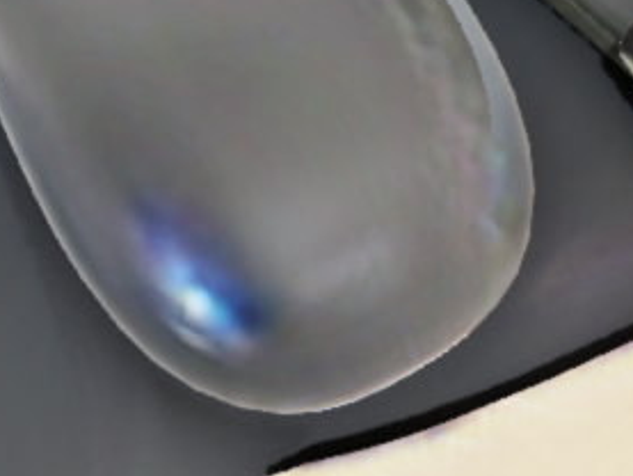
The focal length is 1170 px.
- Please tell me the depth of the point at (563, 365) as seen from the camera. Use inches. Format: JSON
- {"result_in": 6.0}
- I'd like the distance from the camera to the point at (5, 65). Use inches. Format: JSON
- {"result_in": 5.8}
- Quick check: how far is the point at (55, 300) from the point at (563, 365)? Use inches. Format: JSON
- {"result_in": 2.7}
